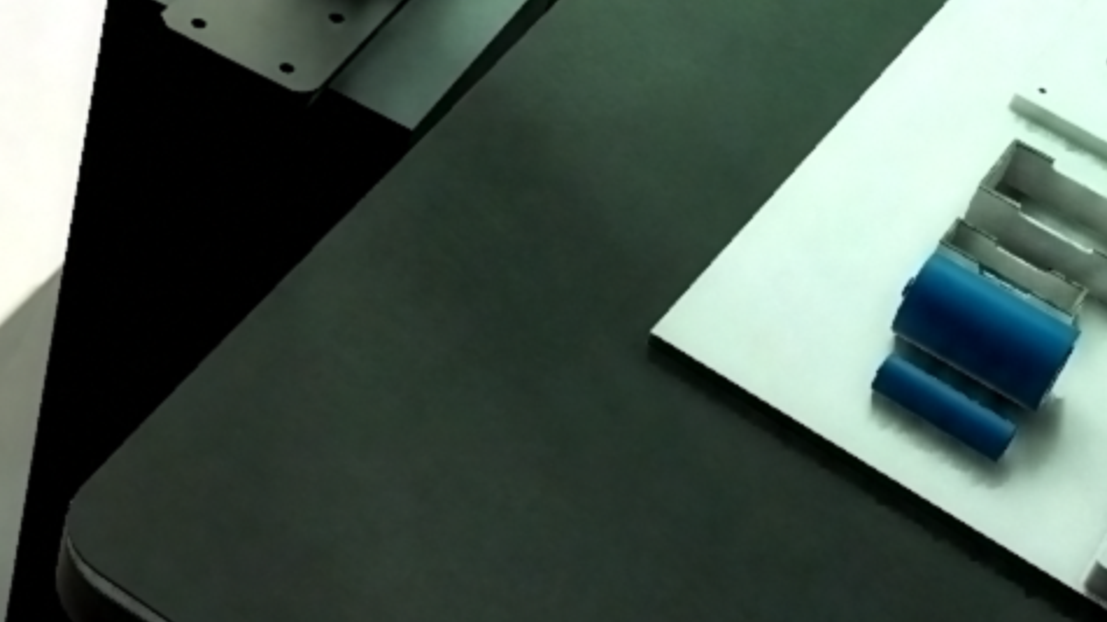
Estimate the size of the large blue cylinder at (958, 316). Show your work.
True size ≈ 6.0 cm
Edge pixels: (904, 286), (1060, 372)
Size in pixels = √((1060 − 904)² + (372 − 286)²) = 178 px
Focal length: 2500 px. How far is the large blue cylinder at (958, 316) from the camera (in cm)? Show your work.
Depth = focal length × true size / size in pixels = 2500 × 6.0 / 178 = 84.3 cm
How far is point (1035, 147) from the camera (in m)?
1.014
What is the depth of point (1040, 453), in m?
0.878
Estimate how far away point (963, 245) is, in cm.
95.3
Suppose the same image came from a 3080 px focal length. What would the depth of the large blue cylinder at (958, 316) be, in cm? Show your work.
Depth = focal length × true size / size in pixels = 3080 × 6.0 / 178 = 103.8 cm
